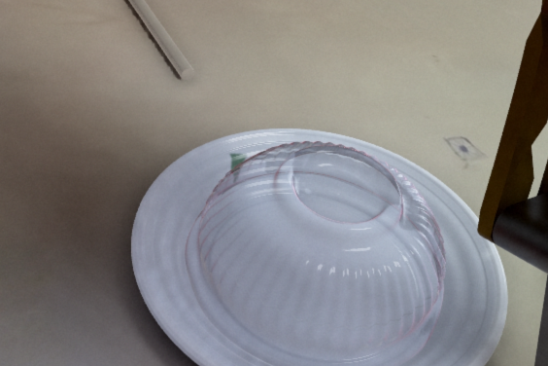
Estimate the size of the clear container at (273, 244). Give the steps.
Actual span ~ 8.8 cm
Edges: (206, 201), (437, 317)
Span in the image = sqrt((437 - 206)**2 + (317 - 201)**2) = 258 px
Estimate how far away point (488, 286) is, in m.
0.251
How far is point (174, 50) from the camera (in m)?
0.336
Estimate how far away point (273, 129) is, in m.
0.290
